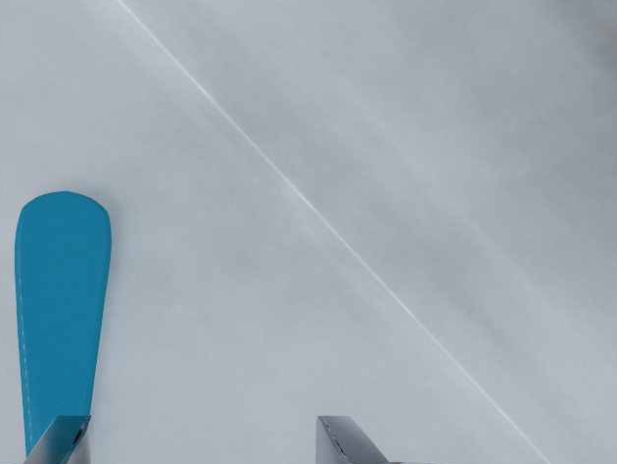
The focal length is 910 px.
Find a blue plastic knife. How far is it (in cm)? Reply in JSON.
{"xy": [56, 359], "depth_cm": 22.4}
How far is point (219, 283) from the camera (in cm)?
23.2
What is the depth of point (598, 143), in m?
0.15
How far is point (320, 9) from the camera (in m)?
0.18
